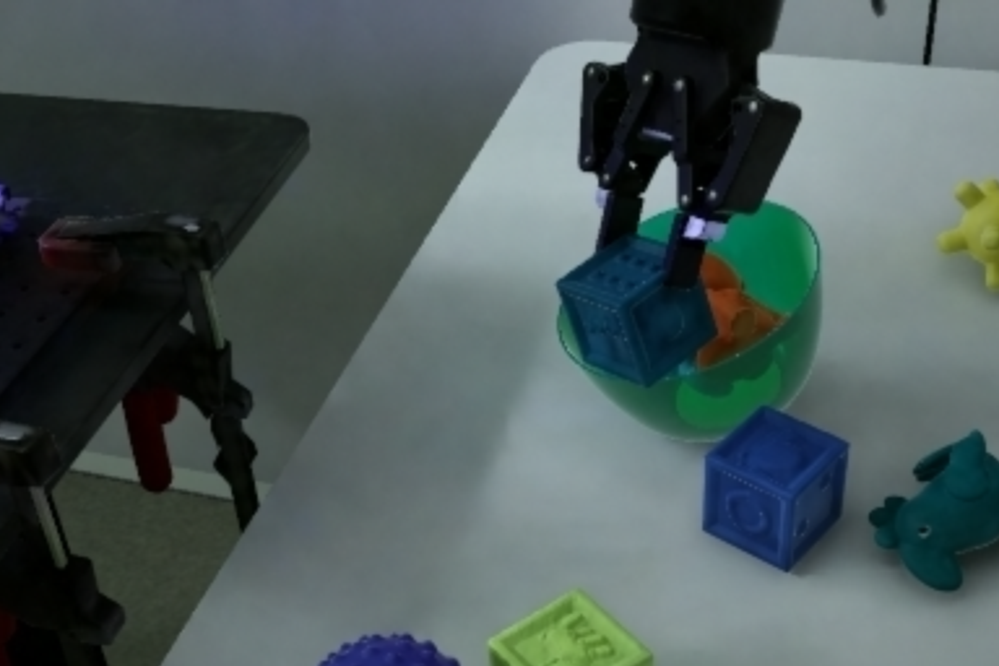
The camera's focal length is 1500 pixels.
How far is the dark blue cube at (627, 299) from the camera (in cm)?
79.9
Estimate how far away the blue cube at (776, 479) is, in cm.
78.6
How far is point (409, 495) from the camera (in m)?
0.845
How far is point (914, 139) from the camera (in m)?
1.119
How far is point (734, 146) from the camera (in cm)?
72.2
